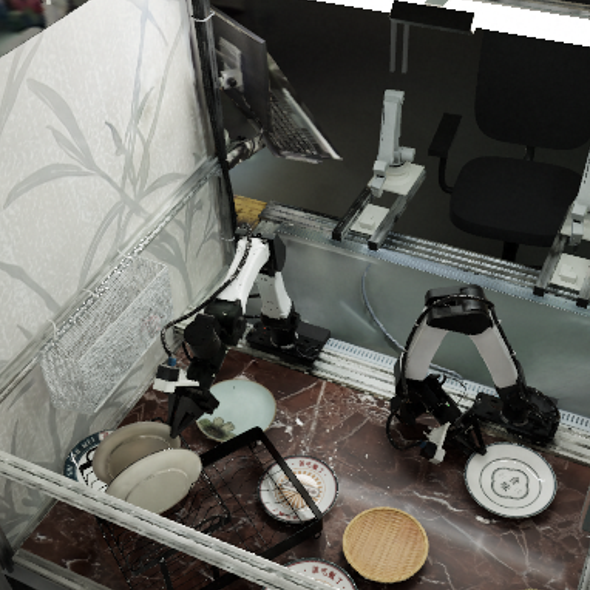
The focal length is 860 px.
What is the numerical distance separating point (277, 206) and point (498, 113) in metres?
1.056

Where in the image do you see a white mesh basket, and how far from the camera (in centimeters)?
[161,301], 198.7 centimeters

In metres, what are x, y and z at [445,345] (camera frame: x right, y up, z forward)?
(0.395, -0.132, 2.243)

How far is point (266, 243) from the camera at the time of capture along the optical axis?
1835 millimetres

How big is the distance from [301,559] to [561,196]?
75.45 inches

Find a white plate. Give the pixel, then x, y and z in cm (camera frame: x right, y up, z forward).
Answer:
(499,490), at (45.3, -43.3, 189.0)

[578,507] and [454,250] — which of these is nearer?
[578,507]

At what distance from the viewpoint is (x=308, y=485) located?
6.312 feet

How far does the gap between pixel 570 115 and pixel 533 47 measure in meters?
0.288

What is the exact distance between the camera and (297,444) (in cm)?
202.0

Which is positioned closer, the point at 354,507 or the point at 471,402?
the point at 354,507

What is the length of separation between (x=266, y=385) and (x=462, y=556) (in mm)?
650

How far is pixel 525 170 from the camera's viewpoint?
10.771 feet

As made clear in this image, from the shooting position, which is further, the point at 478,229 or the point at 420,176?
the point at 478,229

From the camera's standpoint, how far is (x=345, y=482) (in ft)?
6.341

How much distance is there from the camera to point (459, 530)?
1.827 m

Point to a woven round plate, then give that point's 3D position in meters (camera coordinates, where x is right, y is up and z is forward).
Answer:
(385, 536), at (0.192, -0.513, 1.816)

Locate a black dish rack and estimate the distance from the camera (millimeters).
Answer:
(230, 444), 1944 millimeters

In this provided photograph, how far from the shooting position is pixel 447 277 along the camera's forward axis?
2.433m

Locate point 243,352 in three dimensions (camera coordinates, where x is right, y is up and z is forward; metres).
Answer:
(-0.137, -0.153, 2.275)

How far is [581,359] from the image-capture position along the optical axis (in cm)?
218.4
